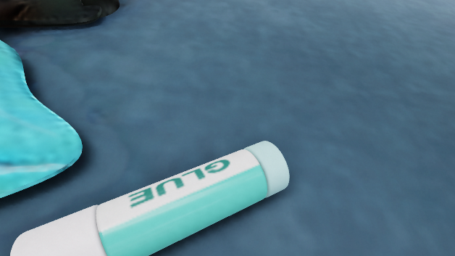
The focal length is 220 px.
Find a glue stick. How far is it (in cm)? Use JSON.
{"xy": [134, 232], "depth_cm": 6.9}
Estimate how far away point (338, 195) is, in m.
0.108
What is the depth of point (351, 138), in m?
0.131
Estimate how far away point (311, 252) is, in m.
0.092
